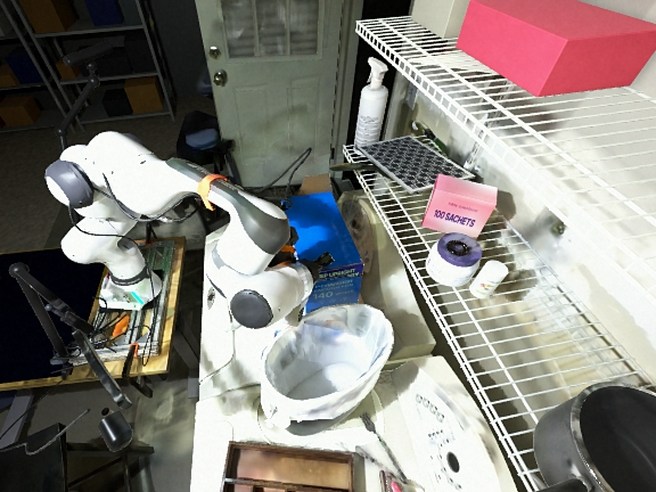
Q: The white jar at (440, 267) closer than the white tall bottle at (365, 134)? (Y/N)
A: Y
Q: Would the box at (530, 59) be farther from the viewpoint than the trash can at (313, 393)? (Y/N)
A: N
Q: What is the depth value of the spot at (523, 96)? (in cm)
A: 84.7
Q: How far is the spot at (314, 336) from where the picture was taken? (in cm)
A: 80.7
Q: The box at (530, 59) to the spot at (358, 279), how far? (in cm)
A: 56.4
